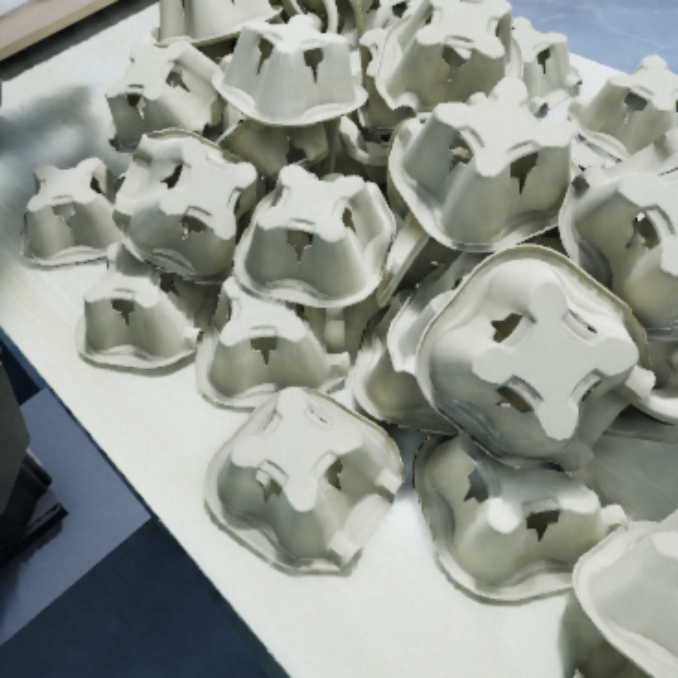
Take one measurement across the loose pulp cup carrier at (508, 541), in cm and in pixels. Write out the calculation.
Physical span: about 7.6 cm
Opposite edges: (494, 598), (526, 470)
Span in pixels = sqrt((526 - 494)^2 + (598 - 470)^2) = 132 px
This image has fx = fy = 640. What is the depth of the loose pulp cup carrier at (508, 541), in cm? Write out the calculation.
Distance from the camera = focal length * physical span / span in pixels = 640 * 7.6 / 132 = 36.8 cm
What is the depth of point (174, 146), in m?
0.449
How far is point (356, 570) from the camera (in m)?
0.378
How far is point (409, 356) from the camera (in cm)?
39.1
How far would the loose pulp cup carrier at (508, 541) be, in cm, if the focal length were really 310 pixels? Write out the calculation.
Distance from the camera = focal length * physical span / span in pixels = 310 * 7.6 / 132 = 17.8 cm
